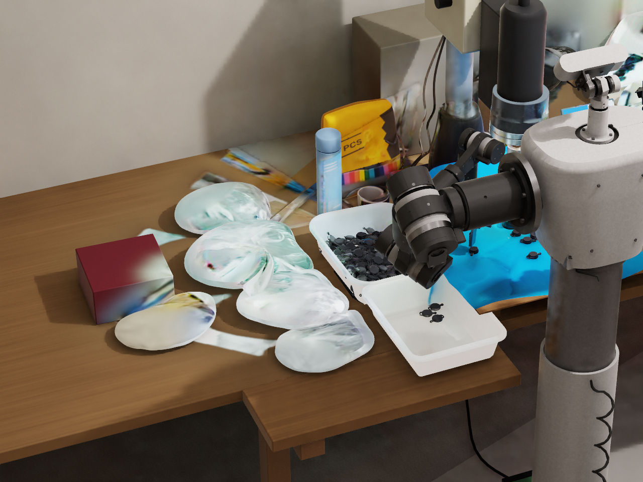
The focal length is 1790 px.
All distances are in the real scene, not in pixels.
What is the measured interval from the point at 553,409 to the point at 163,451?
1403mm

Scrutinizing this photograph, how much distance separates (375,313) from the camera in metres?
4.24

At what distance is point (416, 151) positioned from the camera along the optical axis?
497.9cm

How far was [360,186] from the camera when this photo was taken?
4.79 metres

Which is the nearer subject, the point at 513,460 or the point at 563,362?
the point at 563,362

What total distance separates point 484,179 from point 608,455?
0.87 meters

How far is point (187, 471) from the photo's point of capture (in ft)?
16.39

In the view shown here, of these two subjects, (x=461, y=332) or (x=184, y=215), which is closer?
(x=461, y=332)

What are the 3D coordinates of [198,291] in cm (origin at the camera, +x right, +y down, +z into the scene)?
(-30.2, 12.5, 439.2)

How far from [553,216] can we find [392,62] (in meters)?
1.18

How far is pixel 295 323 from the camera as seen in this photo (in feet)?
14.01

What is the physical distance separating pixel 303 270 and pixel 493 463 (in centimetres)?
94.7

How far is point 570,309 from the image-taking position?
392.7cm

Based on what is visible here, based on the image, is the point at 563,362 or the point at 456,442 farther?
the point at 456,442

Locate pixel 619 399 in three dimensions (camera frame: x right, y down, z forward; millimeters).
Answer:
(869, 463, 5222)

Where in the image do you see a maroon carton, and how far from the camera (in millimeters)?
[131, 281], 4325 millimeters

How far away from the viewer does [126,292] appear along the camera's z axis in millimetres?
4327

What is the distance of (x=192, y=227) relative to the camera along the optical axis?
15.220 ft
